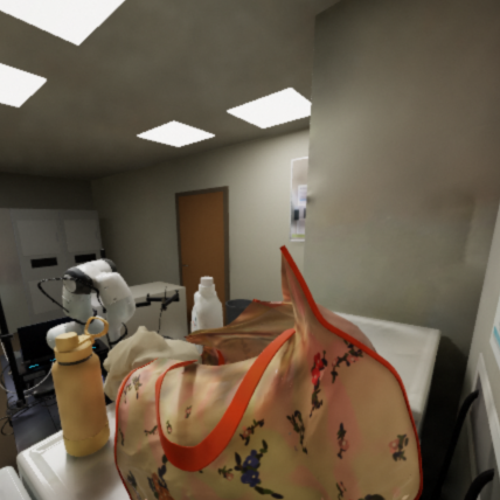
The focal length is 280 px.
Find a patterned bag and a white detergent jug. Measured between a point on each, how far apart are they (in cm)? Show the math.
Patterned bag: pixel (280, 412), depth ≈ 32.2 cm
White detergent jug: pixel (213, 310), depth ≈ 91.4 cm
Offset across the image ≈ 11.2 cm
Depth offset = 91.4 − 32.2 = 59.2 cm
Total distance = √(offset across the image² + depth offset²) = √(11.2² + 59.2²) = 60.3 cm
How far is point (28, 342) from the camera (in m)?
1.470
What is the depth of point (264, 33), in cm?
145.7
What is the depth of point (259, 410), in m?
0.334
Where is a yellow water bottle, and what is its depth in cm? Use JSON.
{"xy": [69, 379], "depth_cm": 54.0}
